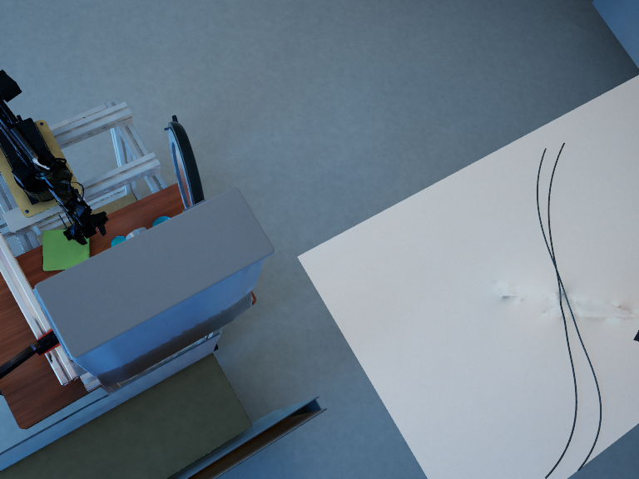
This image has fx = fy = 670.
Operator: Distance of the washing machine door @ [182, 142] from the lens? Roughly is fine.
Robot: The depth of the washing machine door @ [182, 142] is 137 centimetres.
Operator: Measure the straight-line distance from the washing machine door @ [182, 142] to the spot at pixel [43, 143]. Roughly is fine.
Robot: Taking depth into account, the washing machine door @ [182, 142] and the spot at pixel [43, 143] are 41 centimetres apart.
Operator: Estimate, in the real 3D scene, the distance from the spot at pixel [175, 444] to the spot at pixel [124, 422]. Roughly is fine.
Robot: Taking depth into account, the spot at pixel [175, 444] and the spot at pixel [124, 422] are 14 centimetres apart.
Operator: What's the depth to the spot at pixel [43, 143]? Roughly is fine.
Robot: In this image, the depth of the spot at pixel [43, 143] is roughly 156 centimetres.
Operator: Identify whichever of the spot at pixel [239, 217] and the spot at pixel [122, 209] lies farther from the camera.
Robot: For the spot at pixel [239, 217] versus the spot at pixel [122, 209], the deeper object is the spot at pixel [122, 209].
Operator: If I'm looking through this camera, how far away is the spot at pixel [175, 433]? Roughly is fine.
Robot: The spot at pixel [175, 433] is at a depth of 167 centimetres.
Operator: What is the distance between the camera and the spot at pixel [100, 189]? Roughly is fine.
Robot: In camera coordinates, the spot at pixel [100, 189] has a depth of 162 centimetres.
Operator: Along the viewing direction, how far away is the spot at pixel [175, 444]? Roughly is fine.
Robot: Measured from the camera, the spot at pixel [175, 444] is 166 centimetres away.
